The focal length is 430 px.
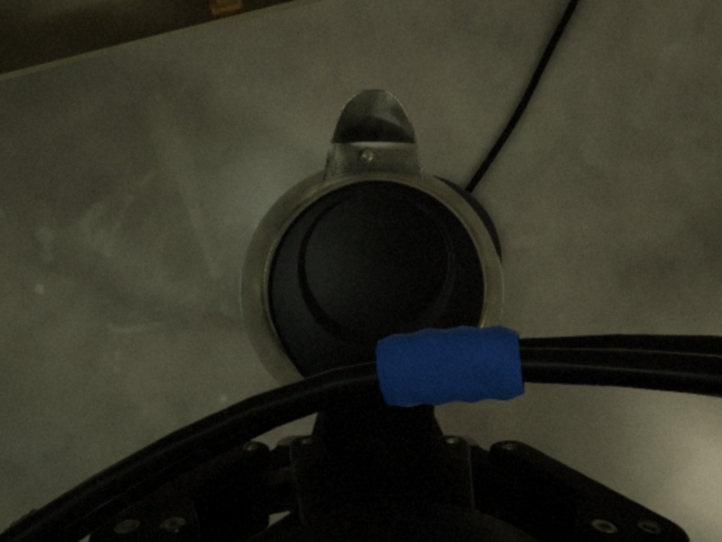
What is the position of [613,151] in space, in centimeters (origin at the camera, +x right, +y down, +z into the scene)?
(24.2, -11.4, 41.1)

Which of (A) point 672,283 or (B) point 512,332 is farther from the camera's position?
(A) point 672,283

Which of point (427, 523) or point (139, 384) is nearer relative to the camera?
point (427, 523)

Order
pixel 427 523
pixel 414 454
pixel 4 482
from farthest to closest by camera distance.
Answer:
pixel 4 482 → pixel 414 454 → pixel 427 523

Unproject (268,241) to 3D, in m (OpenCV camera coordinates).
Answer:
(-0.037, -0.012, 0.170)

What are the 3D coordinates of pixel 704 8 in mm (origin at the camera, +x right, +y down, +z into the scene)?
(330, -252, 412)

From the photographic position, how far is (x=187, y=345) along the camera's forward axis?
40.7 cm

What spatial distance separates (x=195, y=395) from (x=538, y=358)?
1.316 ft

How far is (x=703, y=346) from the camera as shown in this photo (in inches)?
2.47

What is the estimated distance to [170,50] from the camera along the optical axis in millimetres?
407

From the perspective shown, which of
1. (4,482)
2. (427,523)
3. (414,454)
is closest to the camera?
(427,523)

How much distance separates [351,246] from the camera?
0.514ft

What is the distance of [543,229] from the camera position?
0.410 metres

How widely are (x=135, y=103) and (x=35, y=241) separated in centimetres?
16.2

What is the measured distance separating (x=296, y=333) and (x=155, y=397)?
32.3 centimetres

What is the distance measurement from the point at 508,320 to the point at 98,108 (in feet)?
1.447

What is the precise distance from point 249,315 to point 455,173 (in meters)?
0.286

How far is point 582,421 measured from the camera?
41.0 cm

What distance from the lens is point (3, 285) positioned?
405mm

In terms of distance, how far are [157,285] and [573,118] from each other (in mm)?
428

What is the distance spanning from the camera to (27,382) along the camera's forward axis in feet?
1.330

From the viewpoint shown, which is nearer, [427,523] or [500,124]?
[427,523]

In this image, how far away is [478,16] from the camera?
0.410m
